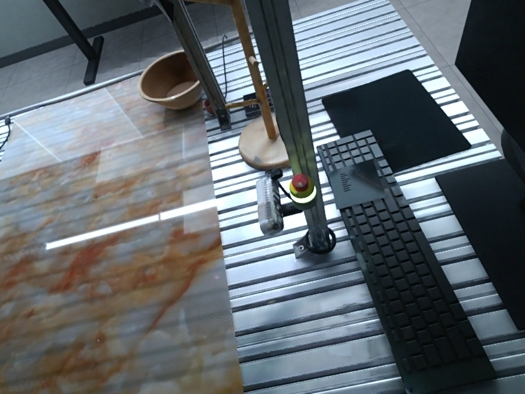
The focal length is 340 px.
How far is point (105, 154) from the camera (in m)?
0.875
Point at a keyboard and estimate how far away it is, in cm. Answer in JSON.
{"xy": [384, 258], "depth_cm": 54.6}
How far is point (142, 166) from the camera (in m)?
0.818
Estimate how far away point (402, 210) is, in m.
0.579
